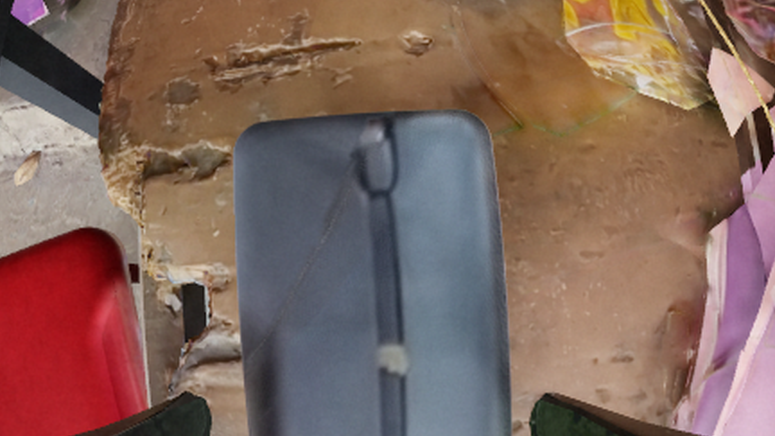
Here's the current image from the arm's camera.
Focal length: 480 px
The side of the gripper that the small blue-grey case at pixel (325, 338) is on is the left.
The horizontal offset in the image from the tool tip to the pink sheet at pixel (714, 271) is 19.8 centimeters right.
To be level with the small blue-grey case at pixel (325, 338), the gripper must still advance 1.5 centimeters.
The TCP must translate sideways to align with the yellow snack wrapper, by 14.7 centimeters right.
Only counting the approach direction, point (652, 101) is forward of the fingertip plane by 16.8 centimeters.
Distance from the claw tips to point (513, 56) is estimated at 20.6 centimeters.
In this image, point (652, 101) sits on the gripper's right.
